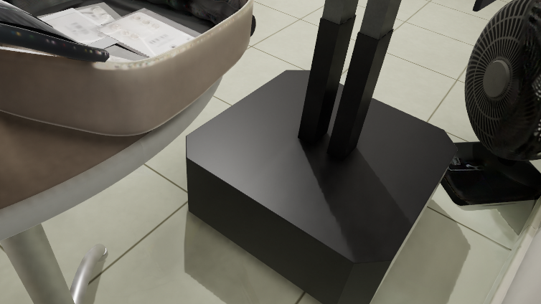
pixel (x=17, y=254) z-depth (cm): 61.5
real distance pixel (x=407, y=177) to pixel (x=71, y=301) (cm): 81.6
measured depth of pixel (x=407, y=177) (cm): 107.8
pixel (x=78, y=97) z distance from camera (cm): 26.6
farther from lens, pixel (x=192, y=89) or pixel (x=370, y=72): pixel (x=370, y=72)
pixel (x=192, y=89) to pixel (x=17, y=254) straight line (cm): 47.9
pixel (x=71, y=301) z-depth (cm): 76.8
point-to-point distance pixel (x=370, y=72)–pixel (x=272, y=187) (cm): 35.2
